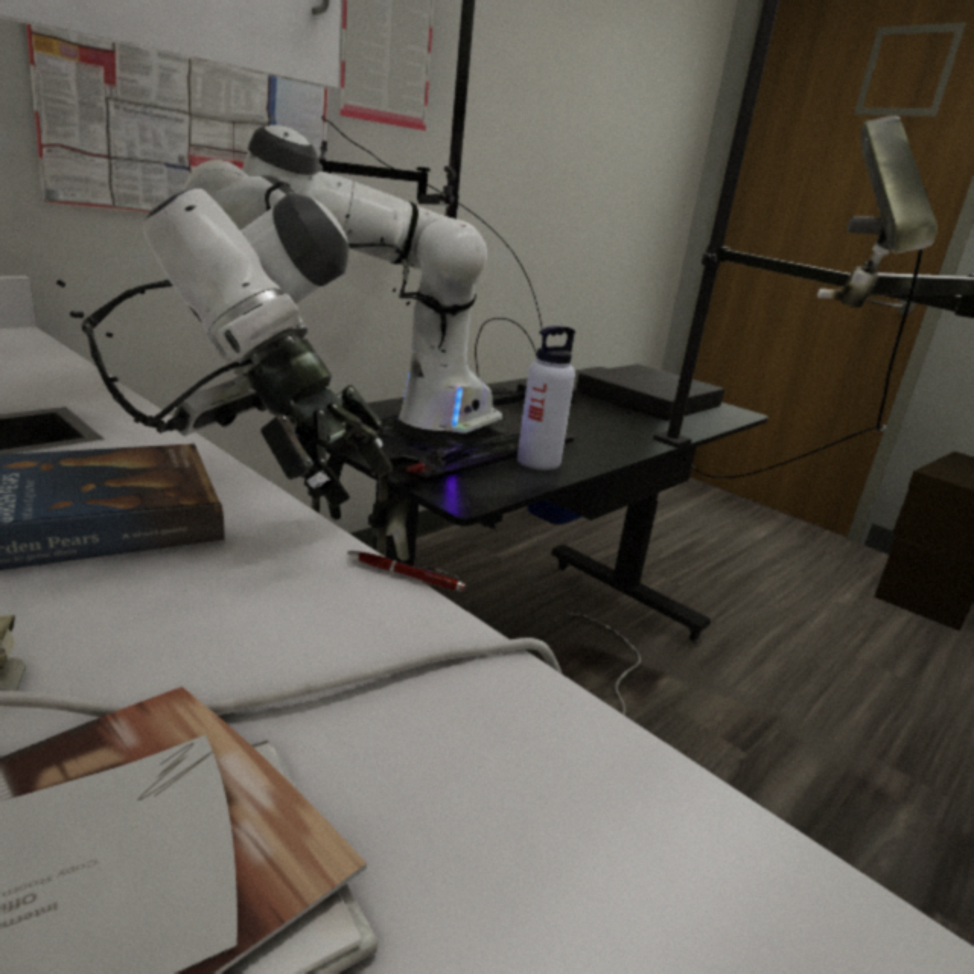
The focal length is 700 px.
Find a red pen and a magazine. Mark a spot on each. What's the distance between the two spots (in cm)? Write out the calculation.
Red pen: pixel (361, 556), depth ≈ 73.7 cm
Magazine: pixel (299, 863), depth ≈ 38.8 cm
Offset in the image plane ≈ 13.9 cm
Depth offset = 73.7 − 38.8 = 34.9 cm
Straight-line distance = √(offset in the image plane² + depth offset²) = √(13.9² + 34.9²) = 37.6 cm
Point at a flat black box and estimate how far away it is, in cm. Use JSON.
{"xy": [661, 385], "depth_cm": 191.8}
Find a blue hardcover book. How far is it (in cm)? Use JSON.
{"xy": [34, 527], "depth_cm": 66.2}
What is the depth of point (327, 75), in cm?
88.3
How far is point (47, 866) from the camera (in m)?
0.37
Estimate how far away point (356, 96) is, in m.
1.88
